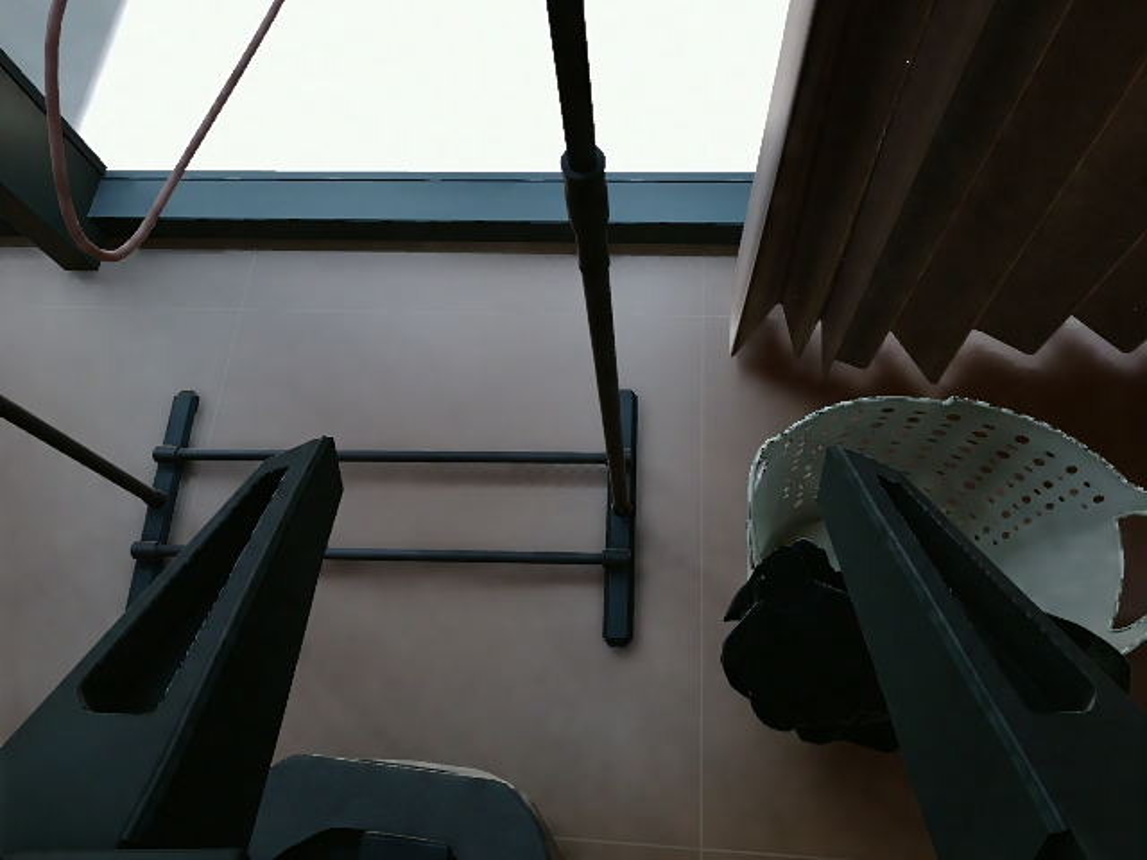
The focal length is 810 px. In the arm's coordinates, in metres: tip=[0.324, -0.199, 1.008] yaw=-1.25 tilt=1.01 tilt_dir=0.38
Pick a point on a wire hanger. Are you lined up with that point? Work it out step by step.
Wire hanger: pixel (51, 49)
Where the gripper would land if it went straight down: (635, 728)
Error right in the picture ~ -0.161 m
Error up in the picture ~ 0.154 m
Picture right, in the arm's axes = (cos(yaw), sin(yaw)) = (cos(-1.25), sin(-1.25)) = (0.315, -0.949)
Picture up, in the arm's axes = (-sin(yaw), cos(yaw)) = (0.949, 0.315)
Move = error right * picture right + error up * picture up = -0.161 * (0.315, -0.949) + 0.154 * (0.949, 0.315) = (0.095, 0.201) m
Target = tip + move = (0.324, -0.199) + (0.095, 0.201) = (0.419, 0.002) m
Length of the move = sqrt(0.095**2 + 0.201**2) = 0.222 m
Lined up (within 0.02 m)? 0.222 >= 0.02, so no
